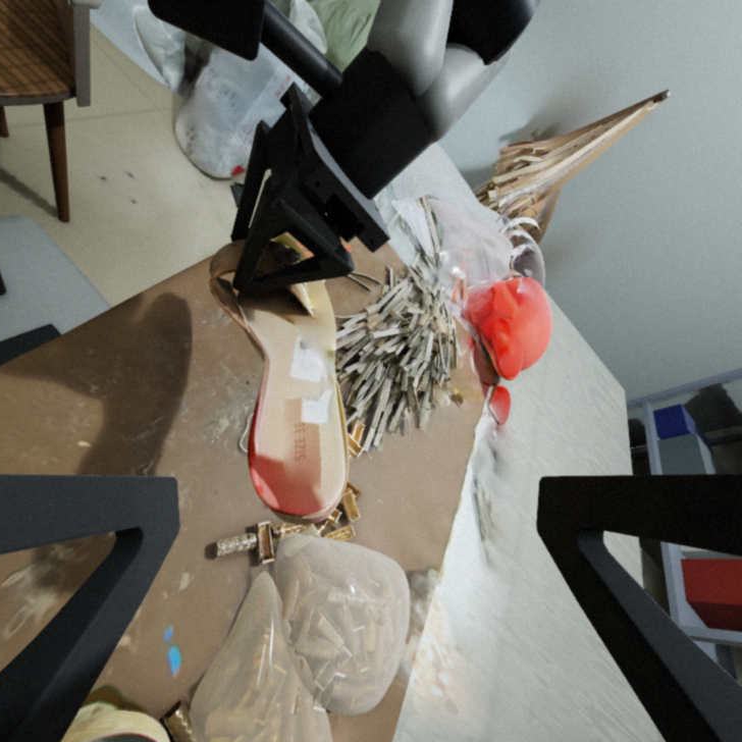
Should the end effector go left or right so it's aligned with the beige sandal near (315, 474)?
Left

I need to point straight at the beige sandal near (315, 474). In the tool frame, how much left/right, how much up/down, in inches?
0.8 inches left, then 1.1 inches down

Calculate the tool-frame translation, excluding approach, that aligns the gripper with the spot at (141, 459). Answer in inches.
7.2 inches left, then 2.2 inches down

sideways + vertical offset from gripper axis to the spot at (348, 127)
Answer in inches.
0.1 inches left, then 5.9 inches up

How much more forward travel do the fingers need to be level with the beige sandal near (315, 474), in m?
0.097 meters

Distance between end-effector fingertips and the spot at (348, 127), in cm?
18.6 centimeters

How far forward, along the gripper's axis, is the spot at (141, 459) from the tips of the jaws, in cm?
20.5 centimeters

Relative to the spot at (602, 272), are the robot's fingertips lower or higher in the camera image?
Lower

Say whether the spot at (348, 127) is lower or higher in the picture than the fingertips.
Higher

